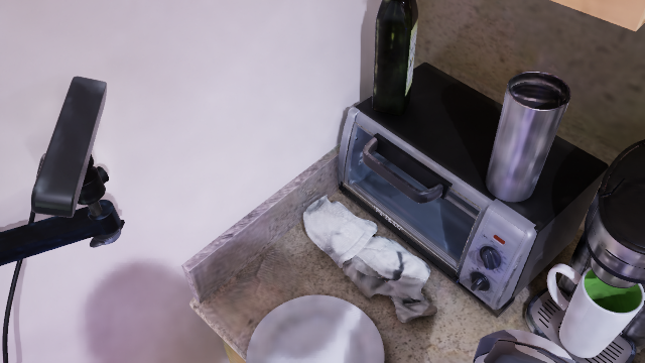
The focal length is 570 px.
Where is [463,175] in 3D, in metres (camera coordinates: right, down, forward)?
(0.221, -0.009, 0.902)

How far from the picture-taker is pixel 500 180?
2.748 ft

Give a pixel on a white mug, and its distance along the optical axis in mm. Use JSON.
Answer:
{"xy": [609, 309], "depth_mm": 880}

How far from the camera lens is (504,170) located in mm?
820

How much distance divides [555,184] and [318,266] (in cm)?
42.9

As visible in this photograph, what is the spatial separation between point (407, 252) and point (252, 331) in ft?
1.00

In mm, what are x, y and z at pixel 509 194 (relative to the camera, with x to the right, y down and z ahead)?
(275, 19, 845)

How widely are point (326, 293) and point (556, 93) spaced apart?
0.50m

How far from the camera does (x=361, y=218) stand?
112.1 centimetres

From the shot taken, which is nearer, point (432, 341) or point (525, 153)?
point (525, 153)

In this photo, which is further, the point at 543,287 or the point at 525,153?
the point at 543,287

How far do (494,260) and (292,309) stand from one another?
342 mm

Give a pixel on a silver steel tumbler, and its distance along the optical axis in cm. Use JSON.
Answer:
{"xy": [520, 122], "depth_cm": 74.7}

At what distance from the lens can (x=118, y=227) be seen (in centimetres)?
61.5

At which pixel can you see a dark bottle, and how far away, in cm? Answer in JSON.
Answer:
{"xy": [389, 92], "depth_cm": 96.6}

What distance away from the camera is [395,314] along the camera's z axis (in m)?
0.98

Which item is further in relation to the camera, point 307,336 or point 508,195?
point 307,336

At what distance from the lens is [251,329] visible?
0.97 metres

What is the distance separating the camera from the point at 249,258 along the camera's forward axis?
1050 millimetres

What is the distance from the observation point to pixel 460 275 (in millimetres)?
962
